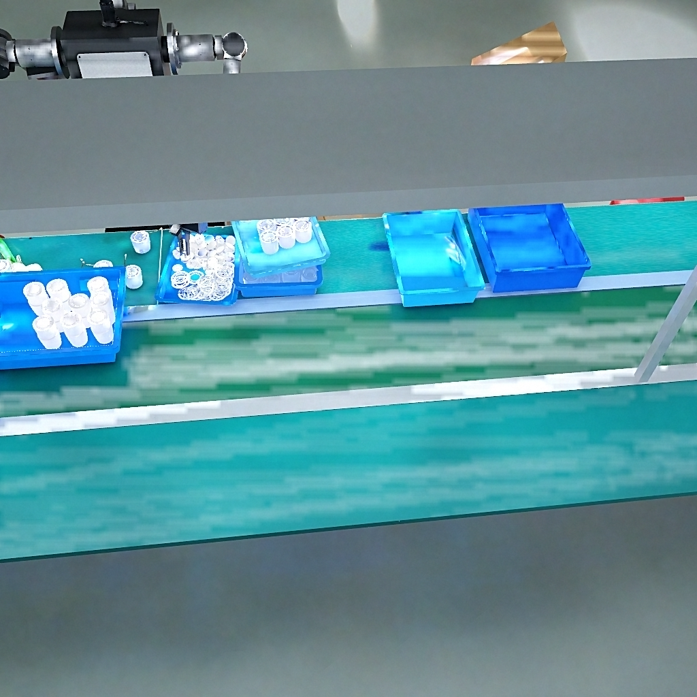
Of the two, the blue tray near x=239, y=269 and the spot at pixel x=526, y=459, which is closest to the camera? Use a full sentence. Between the blue tray near x=239, y=269 and the spot at pixel x=526, y=459, the one that comes first in depth is the spot at pixel x=526, y=459.
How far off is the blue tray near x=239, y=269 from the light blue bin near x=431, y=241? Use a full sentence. The light blue bin near x=431, y=241 and the blue tray near x=239, y=269 sit about 2.2 feet from each other.
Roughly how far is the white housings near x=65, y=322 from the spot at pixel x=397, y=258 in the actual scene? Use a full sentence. The direct distance between the white housings near x=65, y=322 and the spot at pixel x=397, y=258 works out to 3.5 feet.
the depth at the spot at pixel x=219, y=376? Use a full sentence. The depth of the spot at pixel x=219, y=376 is 6.9 feet.
